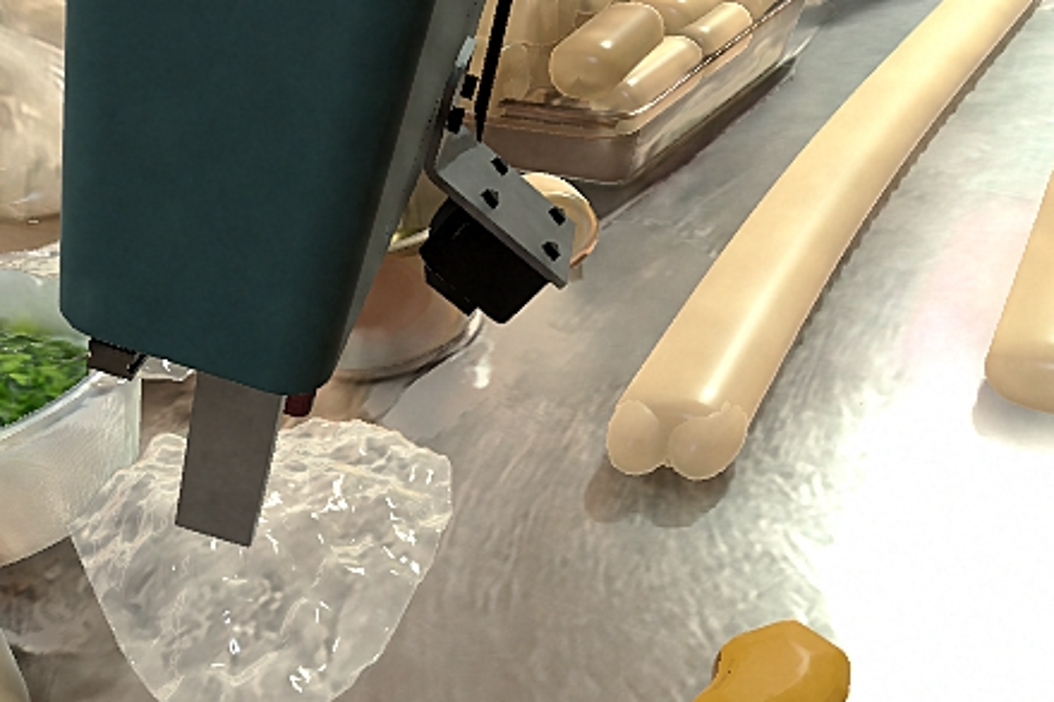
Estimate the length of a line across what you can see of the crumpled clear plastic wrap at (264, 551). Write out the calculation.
True size ≈ 15.2 cm
Opposite edges: (128, 660), (406, 438)
Size in pixels = √((406 − 128)² + (660 − 438)²) = 356 px
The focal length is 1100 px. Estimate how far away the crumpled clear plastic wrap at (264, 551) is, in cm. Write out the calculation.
Distance = focal length × true size ÷ size in pixels = 1100 × 15.2 ÷ 356 = 47.0 cm
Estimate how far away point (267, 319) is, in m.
0.157
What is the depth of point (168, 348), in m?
0.162
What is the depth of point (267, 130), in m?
0.139
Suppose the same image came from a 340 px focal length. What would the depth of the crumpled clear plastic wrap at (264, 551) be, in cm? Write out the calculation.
Distance = focal length × true size ÷ size in pixels = 340 × 15.2 ÷ 356 = 14.5 cm
